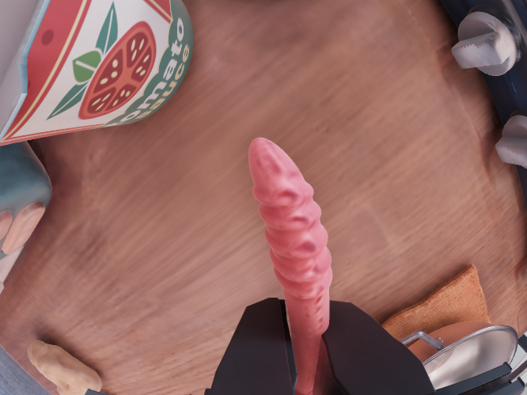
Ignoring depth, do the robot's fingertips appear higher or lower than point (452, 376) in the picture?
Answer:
In the picture, the robot's fingertips appear higher than point (452, 376).
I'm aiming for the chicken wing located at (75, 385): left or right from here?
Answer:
The chicken wing located at (75, 385)? left.
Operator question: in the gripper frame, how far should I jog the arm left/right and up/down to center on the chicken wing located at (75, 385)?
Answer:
You'd move 136 millimetres to the left and 100 millimetres down.
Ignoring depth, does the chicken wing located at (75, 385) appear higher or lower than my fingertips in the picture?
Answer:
The chicken wing located at (75, 385) is lower in the picture.
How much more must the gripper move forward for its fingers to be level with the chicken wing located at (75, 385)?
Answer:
23 millimetres in the pointing direction.
